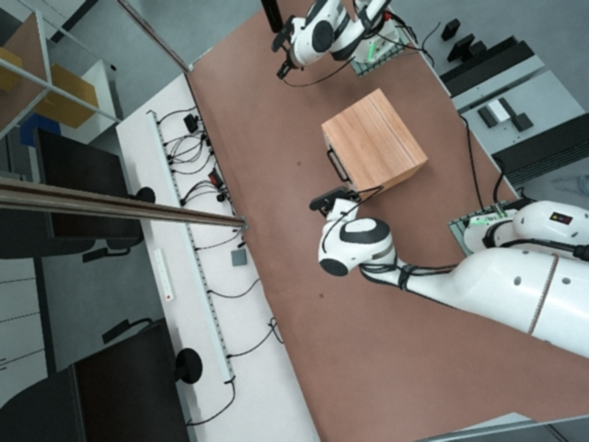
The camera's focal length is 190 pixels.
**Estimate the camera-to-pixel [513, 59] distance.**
Approximately 43 inches.

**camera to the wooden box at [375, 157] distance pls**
Approximately 28 inches.

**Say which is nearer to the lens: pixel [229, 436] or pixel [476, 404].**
Pixel [476, 404].

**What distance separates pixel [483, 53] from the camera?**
Approximately 46 inches.

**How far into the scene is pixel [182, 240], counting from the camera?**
Approximately 47 inches.

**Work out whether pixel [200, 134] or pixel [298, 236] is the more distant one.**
Pixel [200, 134].

